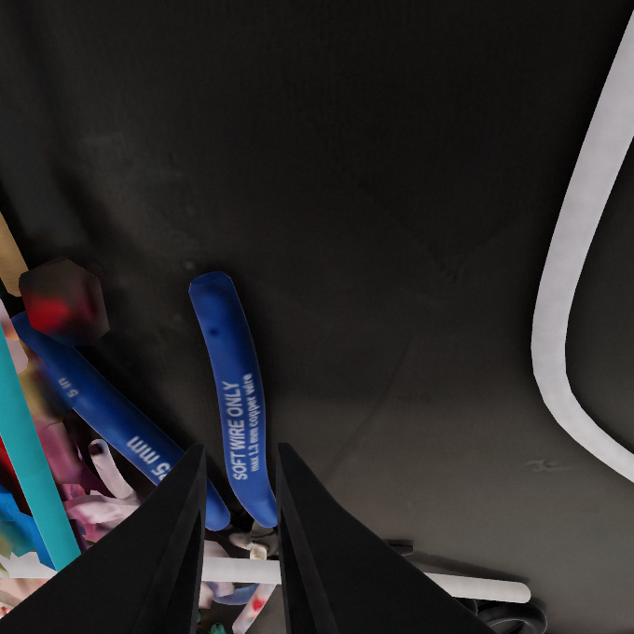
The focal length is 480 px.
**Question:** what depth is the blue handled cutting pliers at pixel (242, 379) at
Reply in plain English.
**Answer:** The depth is 11.8 cm.

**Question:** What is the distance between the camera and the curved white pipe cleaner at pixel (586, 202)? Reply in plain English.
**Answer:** The curved white pipe cleaner at pixel (586, 202) sits about 9.5 cm away.

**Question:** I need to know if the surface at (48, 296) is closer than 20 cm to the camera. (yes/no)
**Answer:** yes

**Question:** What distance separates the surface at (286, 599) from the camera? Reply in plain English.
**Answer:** Estimated at 9.3 cm.

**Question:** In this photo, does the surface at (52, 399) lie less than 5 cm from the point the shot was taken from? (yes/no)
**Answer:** no

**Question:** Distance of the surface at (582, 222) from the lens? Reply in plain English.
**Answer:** 9.7 cm.

